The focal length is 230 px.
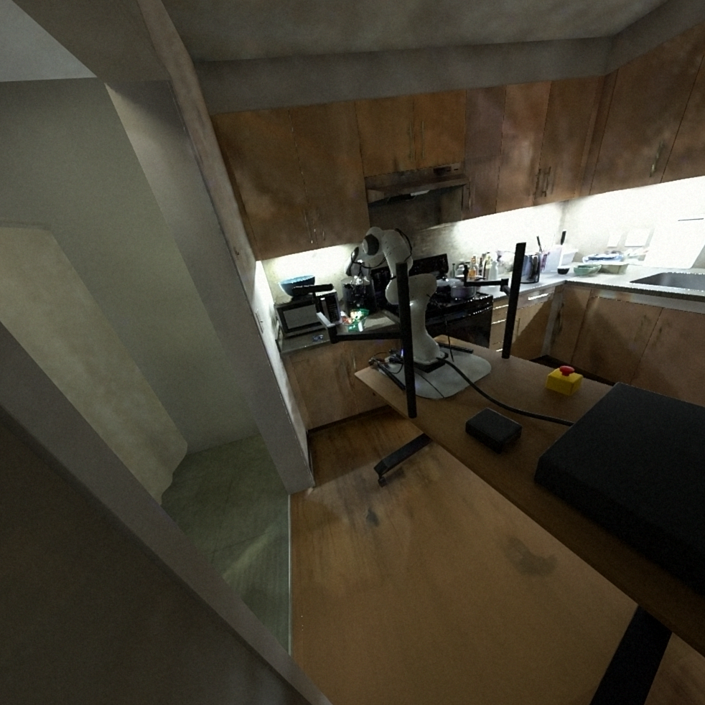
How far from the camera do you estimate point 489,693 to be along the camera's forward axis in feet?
2.695

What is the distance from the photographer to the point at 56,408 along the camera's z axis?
0.666 feet

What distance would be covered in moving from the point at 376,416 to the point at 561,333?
6.108 feet

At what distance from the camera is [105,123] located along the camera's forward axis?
46.81 inches

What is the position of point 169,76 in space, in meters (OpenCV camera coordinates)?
(-0.576, -0.868, 0.726)

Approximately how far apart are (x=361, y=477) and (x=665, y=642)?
1289 millimetres

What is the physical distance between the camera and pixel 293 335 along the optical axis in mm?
1860

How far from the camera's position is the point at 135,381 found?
1.599 metres

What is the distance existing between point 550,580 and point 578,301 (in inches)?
77.32

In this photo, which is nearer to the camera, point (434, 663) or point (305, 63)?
point (434, 663)

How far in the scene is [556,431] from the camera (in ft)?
2.403

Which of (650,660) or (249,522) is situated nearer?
(650,660)

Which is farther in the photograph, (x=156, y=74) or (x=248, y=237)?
(x=248, y=237)

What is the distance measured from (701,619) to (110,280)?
2500 millimetres

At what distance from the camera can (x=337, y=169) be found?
1.507 m

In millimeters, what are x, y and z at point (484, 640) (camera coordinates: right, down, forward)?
(523, 1139, 923)

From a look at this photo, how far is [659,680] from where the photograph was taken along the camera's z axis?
78.5cm
